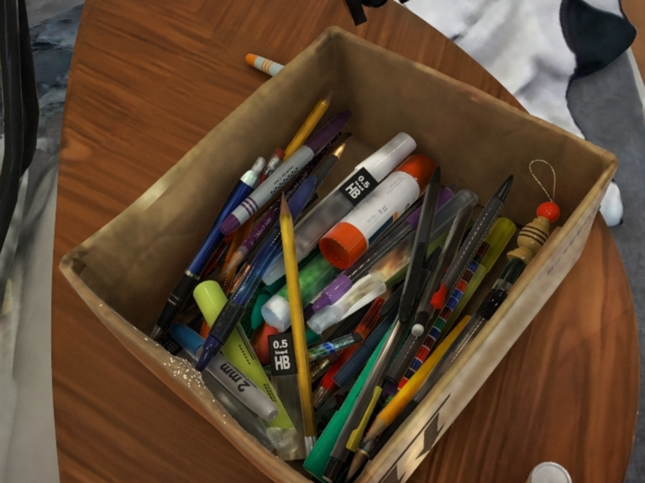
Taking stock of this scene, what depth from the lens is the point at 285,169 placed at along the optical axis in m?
0.419

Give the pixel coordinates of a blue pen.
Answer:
(243, 294)

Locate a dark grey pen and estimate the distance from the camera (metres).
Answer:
(426, 225), 0.390 metres

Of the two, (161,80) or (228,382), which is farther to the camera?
(161,80)

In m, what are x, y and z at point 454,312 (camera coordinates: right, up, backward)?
(0.079, -0.043, -0.382)

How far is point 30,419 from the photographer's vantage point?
76.3 centimetres

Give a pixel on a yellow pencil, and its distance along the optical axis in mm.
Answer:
[296,296], 371 mm

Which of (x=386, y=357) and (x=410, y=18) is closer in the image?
(x=386, y=357)

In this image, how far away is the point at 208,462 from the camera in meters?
0.384

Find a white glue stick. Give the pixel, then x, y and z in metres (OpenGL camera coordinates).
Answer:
(366, 225), at (0.028, 0.010, -0.397)

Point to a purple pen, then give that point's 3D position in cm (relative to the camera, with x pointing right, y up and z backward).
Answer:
(353,277), at (1.8, -2.1, -38.0)

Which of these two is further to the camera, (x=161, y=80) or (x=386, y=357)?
(x=161, y=80)

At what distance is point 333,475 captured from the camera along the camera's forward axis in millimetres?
322

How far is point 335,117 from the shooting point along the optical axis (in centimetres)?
45.2

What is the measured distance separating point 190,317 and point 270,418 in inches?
5.36

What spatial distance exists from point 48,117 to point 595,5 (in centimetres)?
105.2

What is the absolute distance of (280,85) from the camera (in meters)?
0.405

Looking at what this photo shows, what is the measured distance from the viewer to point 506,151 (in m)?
0.387

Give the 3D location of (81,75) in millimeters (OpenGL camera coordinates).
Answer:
(-222, 154, -587)

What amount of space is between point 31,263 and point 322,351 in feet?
2.222

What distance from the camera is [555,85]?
108.5cm

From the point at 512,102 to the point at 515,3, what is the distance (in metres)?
0.748
